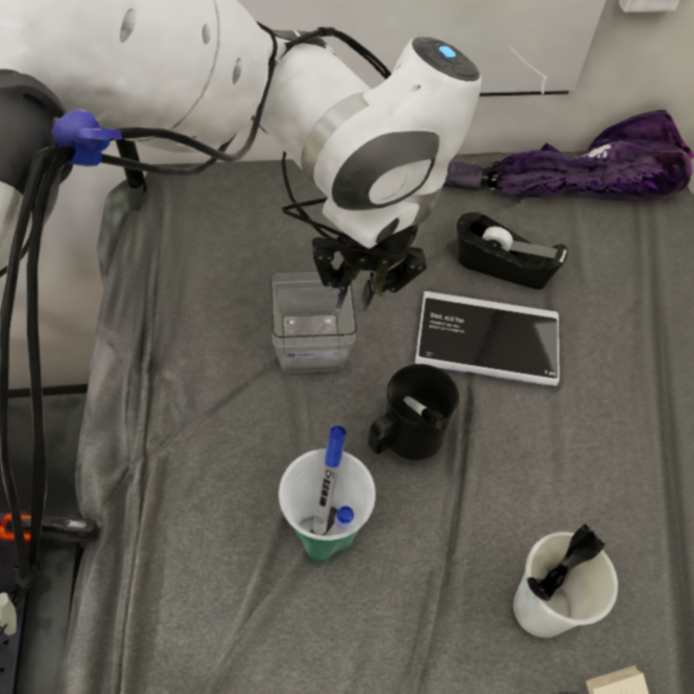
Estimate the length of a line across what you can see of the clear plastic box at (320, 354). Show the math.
True span ≈ 9.1 cm
Edges: (276, 354), (349, 354)
Span in pixels = 349 − 276 = 73 px
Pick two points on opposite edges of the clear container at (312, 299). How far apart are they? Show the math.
True span ≈ 10.1 cm
Edges: (271, 309), (353, 305)
Span in pixels = √((353 − 271)² + (309 − 305)²) = 82 px
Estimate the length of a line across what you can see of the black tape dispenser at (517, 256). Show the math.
True span ≈ 14.9 cm
Edges: (456, 234), (556, 271)
Span in pixels = √((556 − 456)² + (271 − 234)²) = 107 px
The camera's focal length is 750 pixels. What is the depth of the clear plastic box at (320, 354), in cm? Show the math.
Depth = focal length × true span ÷ span in pixels = 750 × 9.1 ÷ 73 = 93.5 cm
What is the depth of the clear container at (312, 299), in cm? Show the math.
Depth = focal length × true span ÷ span in pixels = 750 × 10.1 ÷ 82 = 92.4 cm
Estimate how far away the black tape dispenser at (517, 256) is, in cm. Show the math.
Depth = focal length × true span ÷ span in pixels = 750 × 14.9 ÷ 107 = 104.4 cm
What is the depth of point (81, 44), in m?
0.363
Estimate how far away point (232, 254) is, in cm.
109.7
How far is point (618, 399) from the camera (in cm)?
99.8
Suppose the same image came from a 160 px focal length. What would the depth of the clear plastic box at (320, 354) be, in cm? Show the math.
Depth = focal length × true span ÷ span in pixels = 160 × 9.1 ÷ 73 = 19.9 cm
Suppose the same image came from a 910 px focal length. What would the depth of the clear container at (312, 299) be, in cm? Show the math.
Depth = focal length × true span ÷ span in pixels = 910 × 10.1 ÷ 82 = 112.1 cm
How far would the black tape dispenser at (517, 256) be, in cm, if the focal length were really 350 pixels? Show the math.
Depth = focal length × true span ÷ span in pixels = 350 × 14.9 ÷ 107 = 48.7 cm
